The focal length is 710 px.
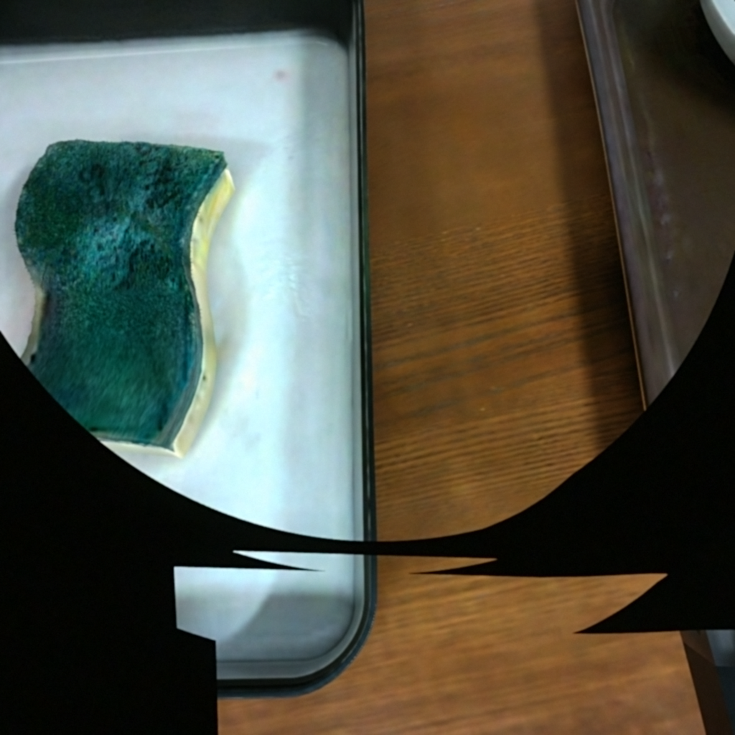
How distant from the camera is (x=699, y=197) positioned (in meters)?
0.279

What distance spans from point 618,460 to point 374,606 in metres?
0.181

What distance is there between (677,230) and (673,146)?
4.1 cm

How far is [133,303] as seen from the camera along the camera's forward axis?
0.239m

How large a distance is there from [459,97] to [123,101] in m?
0.144

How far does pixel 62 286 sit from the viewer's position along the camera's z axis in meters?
0.243

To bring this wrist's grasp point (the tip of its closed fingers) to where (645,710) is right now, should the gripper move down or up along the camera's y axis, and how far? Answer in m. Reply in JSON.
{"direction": "down", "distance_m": 0.084}

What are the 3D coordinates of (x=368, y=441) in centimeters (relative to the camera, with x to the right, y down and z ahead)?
(0.0, 2.1, 20.5)

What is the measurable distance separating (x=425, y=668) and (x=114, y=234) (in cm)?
17.8

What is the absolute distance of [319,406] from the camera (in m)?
0.245

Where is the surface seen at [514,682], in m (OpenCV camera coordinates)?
(0.045, 0.096, 0.219)

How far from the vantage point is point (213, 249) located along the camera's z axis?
0.273 m

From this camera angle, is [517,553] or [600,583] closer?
[517,553]

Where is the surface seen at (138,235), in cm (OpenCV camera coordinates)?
(-8.0, -4.6, 24.9)

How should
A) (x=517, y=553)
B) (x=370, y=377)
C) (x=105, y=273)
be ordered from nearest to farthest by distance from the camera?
(x=517, y=553)
(x=370, y=377)
(x=105, y=273)

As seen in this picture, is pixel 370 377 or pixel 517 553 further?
pixel 370 377

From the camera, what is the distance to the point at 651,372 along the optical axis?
237 mm

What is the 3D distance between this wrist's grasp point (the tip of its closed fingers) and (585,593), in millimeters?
141

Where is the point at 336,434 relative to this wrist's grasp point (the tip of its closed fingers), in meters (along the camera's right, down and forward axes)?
(-0.013, 0.004, 0.125)

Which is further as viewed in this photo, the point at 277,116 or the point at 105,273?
the point at 277,116

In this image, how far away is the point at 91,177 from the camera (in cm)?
25.9

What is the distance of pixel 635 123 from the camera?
29.5 cm

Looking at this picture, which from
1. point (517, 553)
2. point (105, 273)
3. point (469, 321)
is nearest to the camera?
point (517, 553)

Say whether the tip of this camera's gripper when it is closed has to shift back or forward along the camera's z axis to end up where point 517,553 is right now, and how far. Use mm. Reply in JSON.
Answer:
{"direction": "back", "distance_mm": 99}

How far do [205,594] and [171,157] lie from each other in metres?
0.153

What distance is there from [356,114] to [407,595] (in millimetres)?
167

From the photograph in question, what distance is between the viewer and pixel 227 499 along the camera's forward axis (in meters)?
0.235
